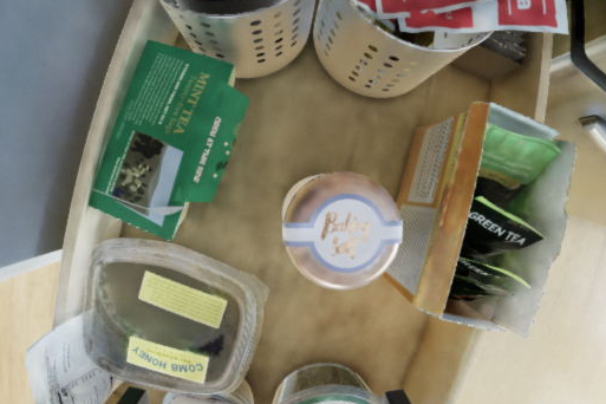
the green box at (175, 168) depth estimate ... 24.9cm
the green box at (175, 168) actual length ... 12.7cm
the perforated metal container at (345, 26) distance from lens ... 22.7cm
